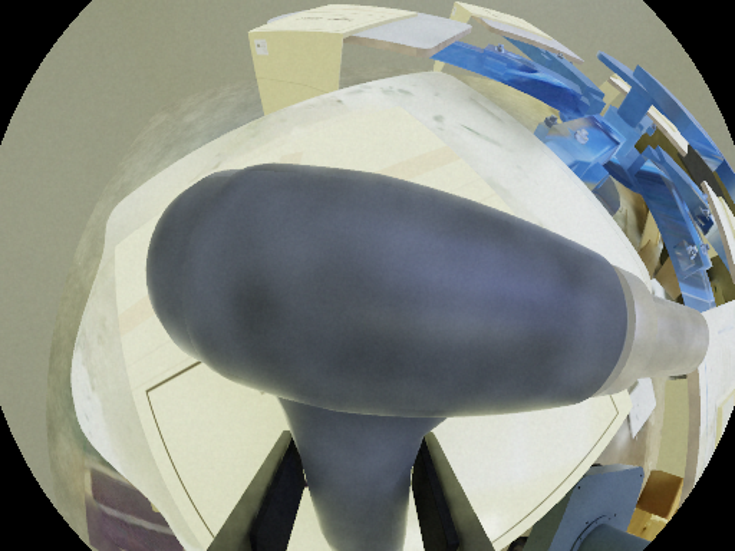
The hot air blower @ x=461, y=320 is how far from the camera? Roughly is fine. Write numbers in words.
Four centimetres.
From the camera's viewpoint, is pixel x=282, y=119 closer in than pixel x=300, y=72? (yes/no)
Yes.
Find the depth of pixel x=422, y=167. Roughly is fine. Write numbers in words.
Nineteen centimetres.
Quick one: depth of pixel x=596, y=178? Roughly is fine. Write numbers in words.
Twenty-five centimetres.
Which is nearer to the camera, would you say: pixel x=257, y=346 or pixel x=296, y=457?
Pixel x=257, y=346.
How far is the hot air blower @ x=461, y=320 located from pixel x=300, y=72? Roughly is fine. Write numbers in words.
Sixty-four centimetres.
Give the depth of pixel x=424, y=155 relative to the camera. Roughly is fine. Write numbers in words.
Twenty centimetres.
What is the direct line distance between pixel x=596, y=178 and pixel x=282, y=119? Roughly is fine. Write numbers in words.
Forty centimetres.
